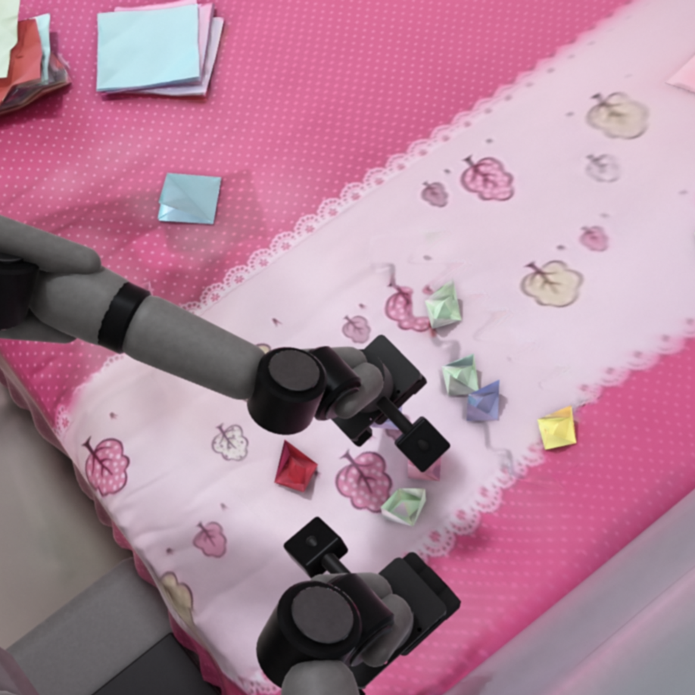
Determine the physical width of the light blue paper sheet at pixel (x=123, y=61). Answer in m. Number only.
0.14

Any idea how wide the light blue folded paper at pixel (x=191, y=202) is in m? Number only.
0.07

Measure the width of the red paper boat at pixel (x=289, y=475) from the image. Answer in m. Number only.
0.04

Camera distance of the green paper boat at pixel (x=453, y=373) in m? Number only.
1.33

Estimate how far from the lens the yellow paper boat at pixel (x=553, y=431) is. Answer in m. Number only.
1.27

